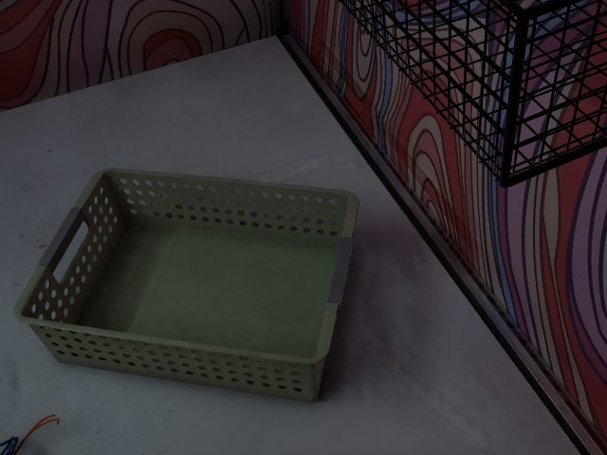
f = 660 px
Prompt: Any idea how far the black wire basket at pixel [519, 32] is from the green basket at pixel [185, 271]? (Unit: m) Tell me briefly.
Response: About 0.558 m apart.

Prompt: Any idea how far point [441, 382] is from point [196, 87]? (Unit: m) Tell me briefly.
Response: About 0.571 m apart.

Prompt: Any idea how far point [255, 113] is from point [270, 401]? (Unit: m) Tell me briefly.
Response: About 0.442 m apart.

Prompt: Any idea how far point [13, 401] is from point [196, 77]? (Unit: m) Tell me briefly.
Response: About 0.543 m apart.

